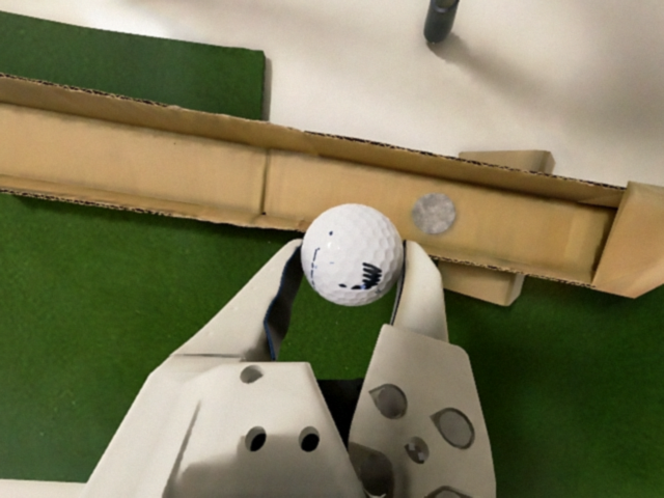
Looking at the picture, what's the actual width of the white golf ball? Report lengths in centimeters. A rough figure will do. 4
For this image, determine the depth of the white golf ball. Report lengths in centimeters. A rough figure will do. 9
